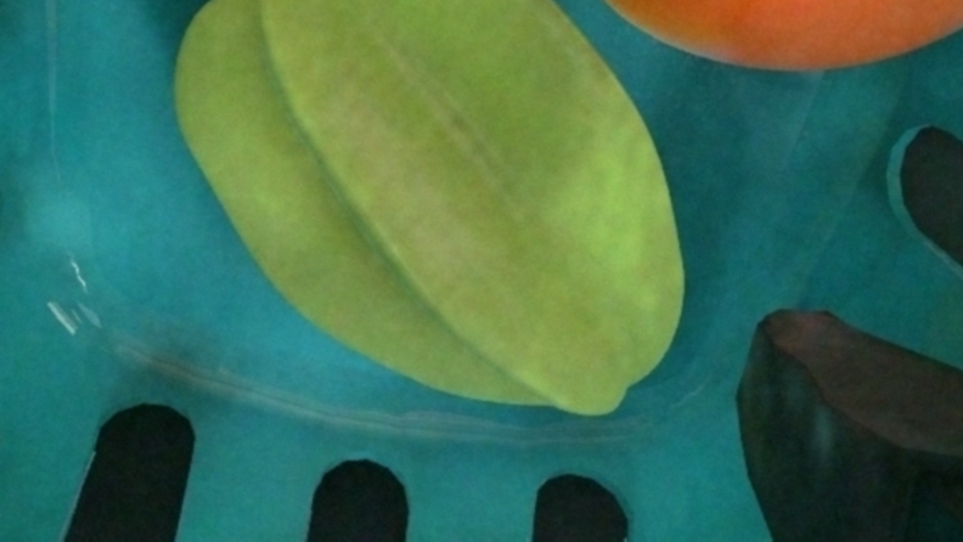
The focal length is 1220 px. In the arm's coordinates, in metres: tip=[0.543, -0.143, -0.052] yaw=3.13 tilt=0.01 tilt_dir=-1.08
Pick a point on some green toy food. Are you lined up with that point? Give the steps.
Green toy food: pixel (508, 209)
Going straight down, the gripper lands at: (392, 255)
Offset right in the image ~ 0.012 m
Offset up in the image ~ -0.001 m
Image right, in the arm's axes = (cos(yaw), sin(yaw)) = (cos(3.13), sin(3.13)) = (-1.000, 0.012)
Image up, in the arm's axes = (-sin(yaw), cos(yaw)) = (-0.012, -1.000)
Move = offset right * image right + offset up * image up = 0.012 * (-1.000, 0.012) + (-0.001) * (-0.012, -1.000) = (-0.012, 0.001) m
Goal = tip + move = (0.543, -0.143) + (-0.012, 0.001) = (0.531, -0.142) m
Distance to move = sqrt((-0.012)**2 + 0.001**2) = 0.012 m
Lined up (within 0.02 m)? 0.012 < 0.02, so yes
